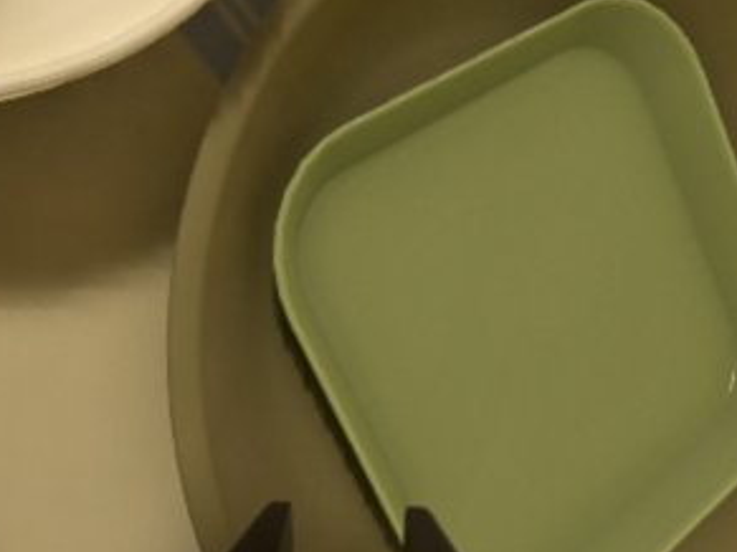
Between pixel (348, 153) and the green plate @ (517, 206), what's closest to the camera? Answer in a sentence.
Looking at pixel (348, 153) and the green plate @ (517, 206), what sits nearer the lens is pixel (348, 153).

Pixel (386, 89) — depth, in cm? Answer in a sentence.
Along the camera's viewing axis, pixel (386, 89) is 18.3 cm out.

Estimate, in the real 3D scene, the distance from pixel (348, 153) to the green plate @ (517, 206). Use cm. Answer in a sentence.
Between pixel (348, 153) and the green plate @ (517, 206), the distance is 5.2 cm.

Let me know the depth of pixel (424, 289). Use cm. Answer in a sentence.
Pixel (424, 289) has a depth from the camera of 18.3 cm.

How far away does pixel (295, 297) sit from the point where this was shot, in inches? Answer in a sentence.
Measured from the camera, pixel (295, 297) is 6.2 in away.

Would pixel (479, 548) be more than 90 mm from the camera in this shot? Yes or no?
Yes

